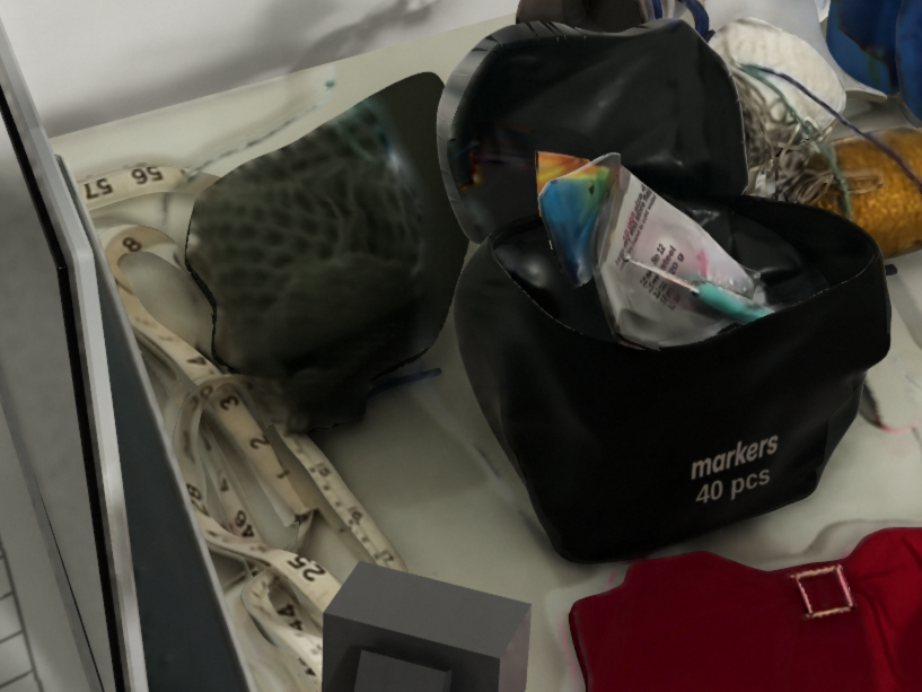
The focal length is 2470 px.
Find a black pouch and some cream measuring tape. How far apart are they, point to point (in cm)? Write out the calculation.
Black pouch: at (663, 474), depth ≈ 95.7 cm
Cream measuring tape: at (274, 572), depth ≈ 98.9 cm
Gap across the image ≈ 15.7 cm
Depth gap = 98.9 − 95.7 = 3.2 cm
Straight-line distance = √(gap across the image² + depth gap²) = √(15.7² + 3.2²) = 16.0 cm
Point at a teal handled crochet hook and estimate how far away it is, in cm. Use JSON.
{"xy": [720, 303], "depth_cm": 95.5}
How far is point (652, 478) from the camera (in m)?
0.96
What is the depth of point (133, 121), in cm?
121.8
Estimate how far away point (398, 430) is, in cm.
105.1
